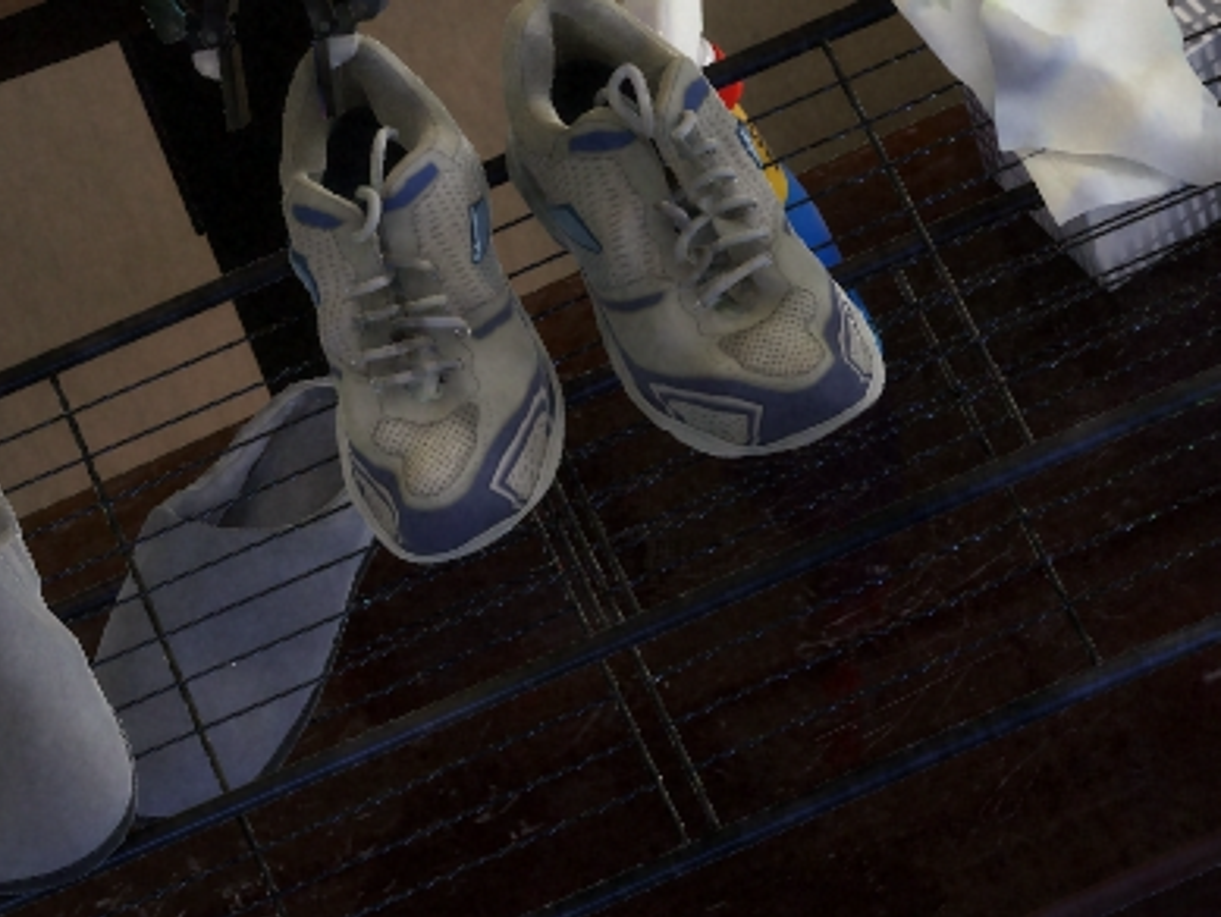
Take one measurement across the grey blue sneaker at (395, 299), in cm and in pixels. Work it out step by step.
True size ≈ 9.0 cm
Opposite edges: (317, 319), (503, 273)
Apparent size = √((503 - 317)² + (319 - 273)²) = 192 px
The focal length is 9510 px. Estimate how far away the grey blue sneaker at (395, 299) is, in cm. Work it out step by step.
Distance = focal length · true size / apparent size = 9510 · 9.0 / 192 = 445.8 cm
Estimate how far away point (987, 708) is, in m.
4.64
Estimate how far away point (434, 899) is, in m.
4.66
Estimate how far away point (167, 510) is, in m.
4.55
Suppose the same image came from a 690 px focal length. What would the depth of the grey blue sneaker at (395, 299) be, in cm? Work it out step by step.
Distance = focal length · true size / apparent size = 690 · 9.0 / 192 = 32.3 cm
